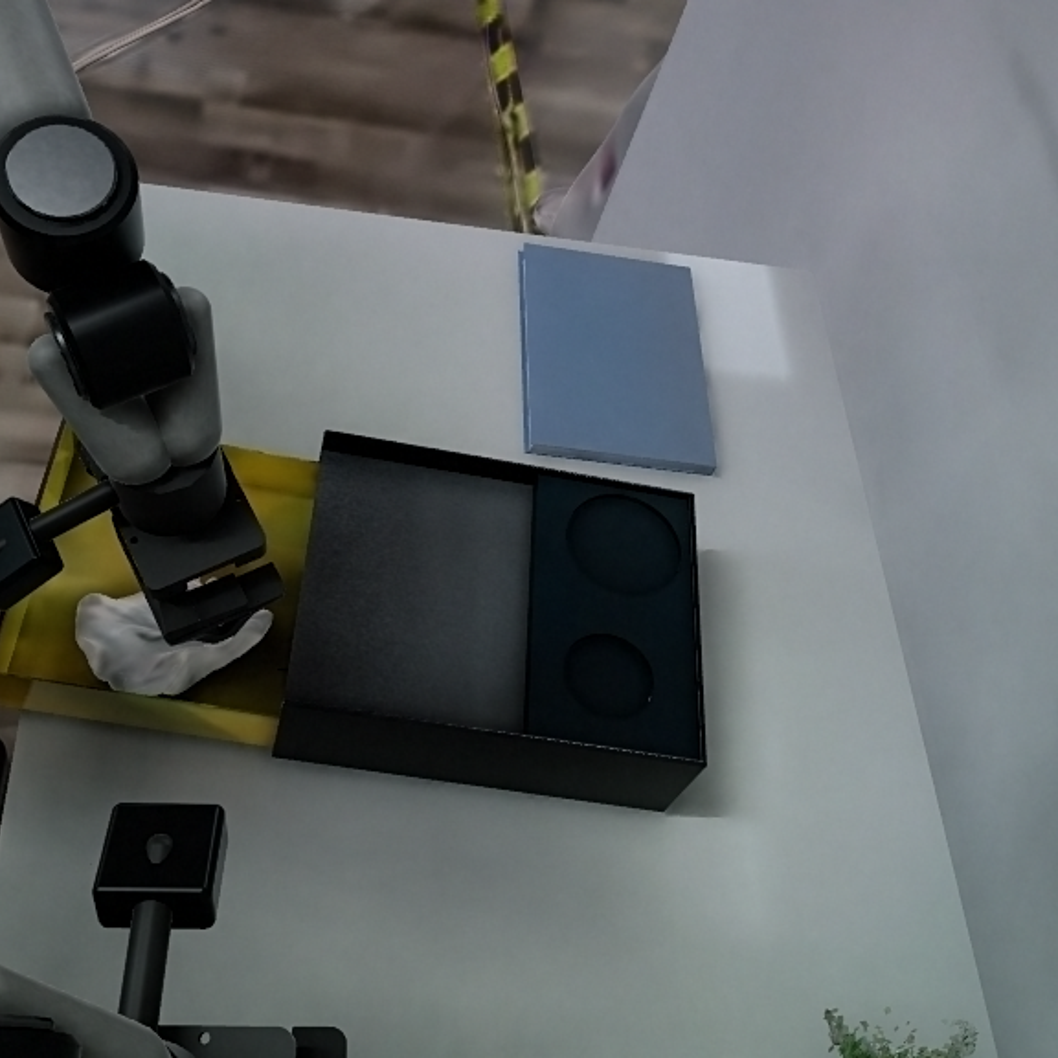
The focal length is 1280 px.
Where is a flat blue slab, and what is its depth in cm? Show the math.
Position in the image: (632, 401)
Edges: (521, 362), (701, 356)
Span in pixels = sqrt((701 - 521)^2 + (362 - 356)^2) = 180 px
Actual span: about 14.9 cm
Depth = focal length * actual span / span in pixels = 1280 * 14.9 / 180 = 106.0 cm
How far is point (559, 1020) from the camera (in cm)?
73.9
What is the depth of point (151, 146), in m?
2.120
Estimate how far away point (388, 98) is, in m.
2.300
